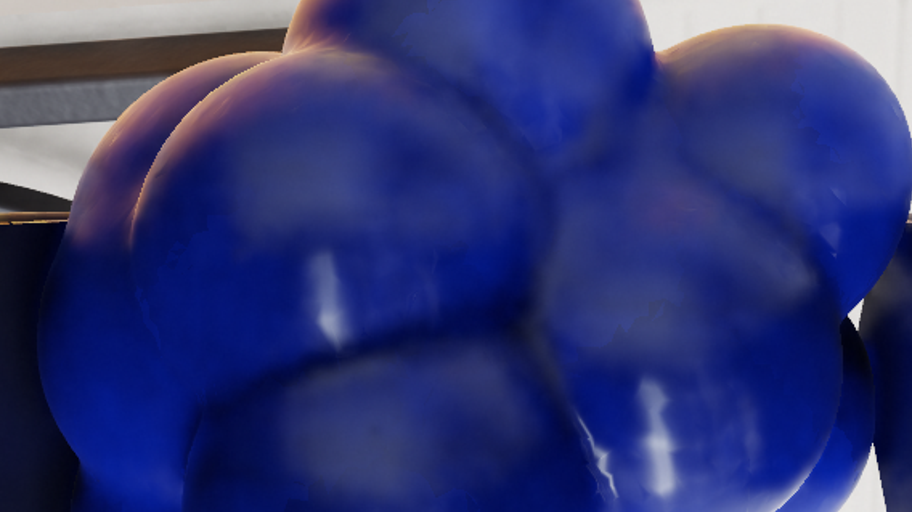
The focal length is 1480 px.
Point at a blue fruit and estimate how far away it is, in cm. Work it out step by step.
Position in the image: (516, 231)
Opposite edges: (64, 230), (903, 230)
Apparent size = 903 − 64 = 839 px
Real size ≈ 4.4 cm
Depth = focal length × real size / apparent size = 1480 × 4.4 / 839 = 7.8 cm
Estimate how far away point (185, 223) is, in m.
0.068
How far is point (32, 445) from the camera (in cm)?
7.8
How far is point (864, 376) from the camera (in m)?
0.089
